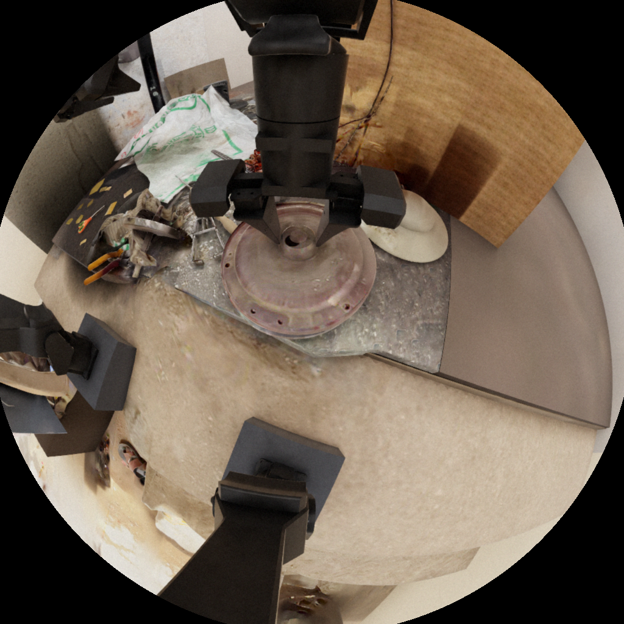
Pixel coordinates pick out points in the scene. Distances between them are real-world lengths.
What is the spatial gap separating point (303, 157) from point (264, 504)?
231 millimetres

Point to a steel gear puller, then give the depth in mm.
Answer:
(198, 262), 320 mm

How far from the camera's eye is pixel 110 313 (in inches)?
13.65

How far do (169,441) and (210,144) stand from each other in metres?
0.72

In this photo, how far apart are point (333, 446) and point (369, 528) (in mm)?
192

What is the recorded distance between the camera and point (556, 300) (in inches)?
14.32

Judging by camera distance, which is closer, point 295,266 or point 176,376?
point 295,266

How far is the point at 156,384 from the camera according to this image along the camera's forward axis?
0.33m

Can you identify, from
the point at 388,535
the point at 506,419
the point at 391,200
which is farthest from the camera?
the point at 506,419

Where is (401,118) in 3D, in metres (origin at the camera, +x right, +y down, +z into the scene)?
(0.170, -0.365, 0.284)

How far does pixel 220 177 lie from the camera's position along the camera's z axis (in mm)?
153

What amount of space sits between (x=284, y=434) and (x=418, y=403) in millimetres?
219

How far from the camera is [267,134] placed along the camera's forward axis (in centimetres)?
10.7

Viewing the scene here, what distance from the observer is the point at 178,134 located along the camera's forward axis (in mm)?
462

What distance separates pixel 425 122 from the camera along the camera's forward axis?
0.876 ft

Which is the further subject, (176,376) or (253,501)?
(176,376)

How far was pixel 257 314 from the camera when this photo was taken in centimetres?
23.9

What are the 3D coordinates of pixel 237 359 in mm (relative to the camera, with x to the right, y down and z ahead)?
(-114, 72, 324)
